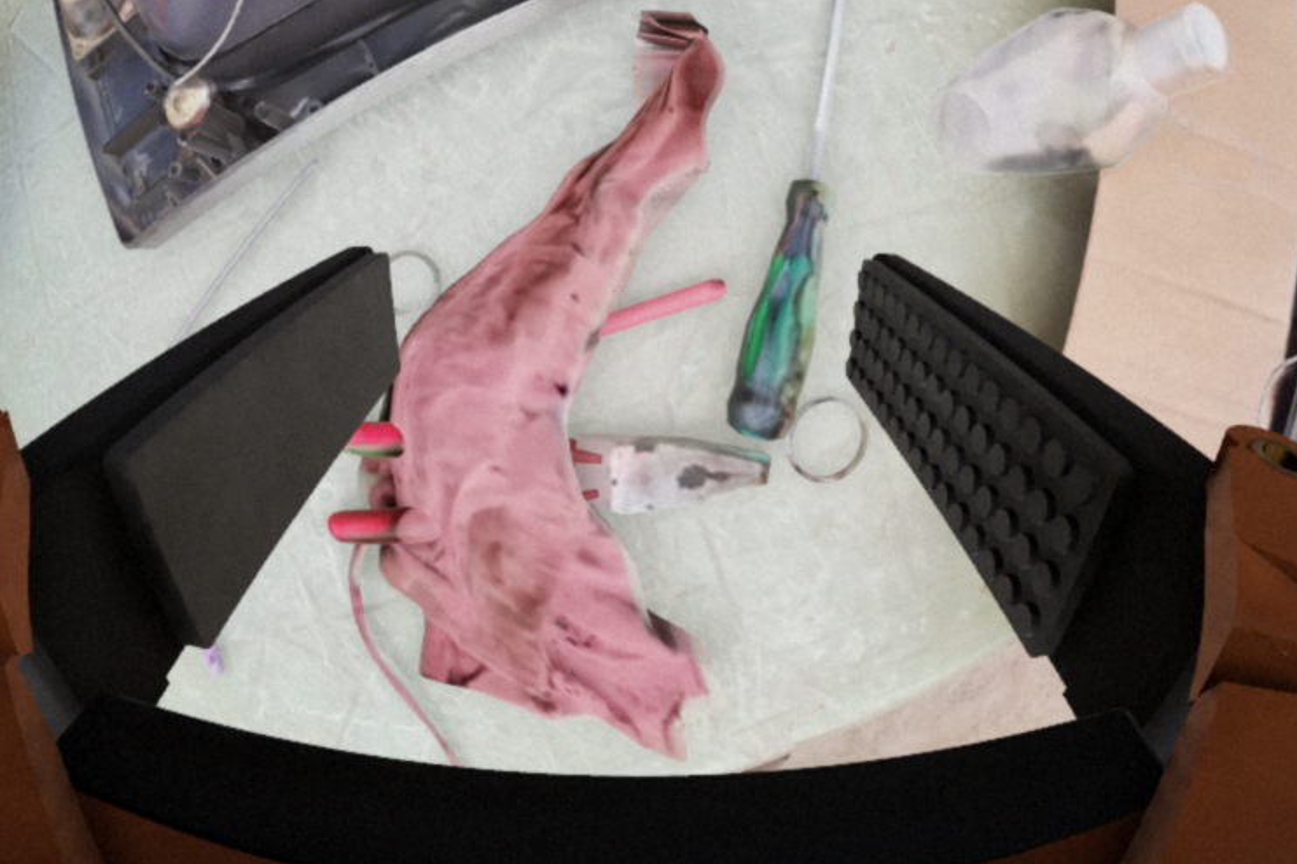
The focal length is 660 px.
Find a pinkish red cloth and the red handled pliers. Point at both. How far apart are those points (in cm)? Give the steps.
Pinkish red cloth: pixel (581, 625), depth ≈ 28.6 cm
Red handled pliers: pixel (602, 478), depth ≈ 29.0 cm
Difference across the image ≈ 6.9 cm
Depth difference = 29.0 - 28.6 = 0.4 cm
Straight-line distance = √(difference across the image² + depth difference²) = √(6.9² + 0.4²) = 6.9 cm
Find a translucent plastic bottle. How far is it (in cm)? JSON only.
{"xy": [1030, 105], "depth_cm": 20.8}
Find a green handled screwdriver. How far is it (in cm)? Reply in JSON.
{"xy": [782, 369], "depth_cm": 27.5}
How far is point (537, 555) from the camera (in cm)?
28.2
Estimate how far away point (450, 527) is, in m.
0.279
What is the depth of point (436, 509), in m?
0.279
